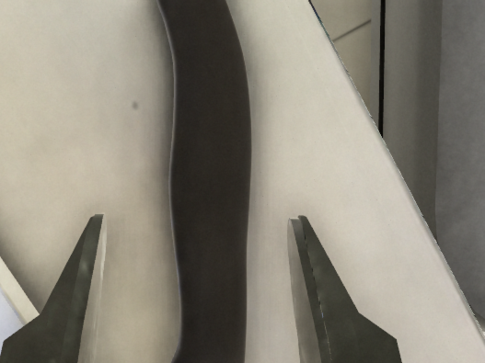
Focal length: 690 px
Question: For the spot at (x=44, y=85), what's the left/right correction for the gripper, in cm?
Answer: Just about 3.4 cm left.

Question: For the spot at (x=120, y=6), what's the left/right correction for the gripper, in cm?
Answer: Just about 1.7 cm left.

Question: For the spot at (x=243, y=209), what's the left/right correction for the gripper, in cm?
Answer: Just about 1.0 cm right.

